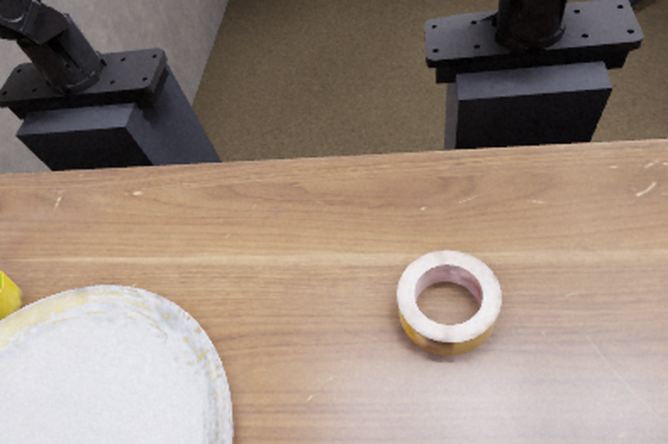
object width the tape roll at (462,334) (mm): 67
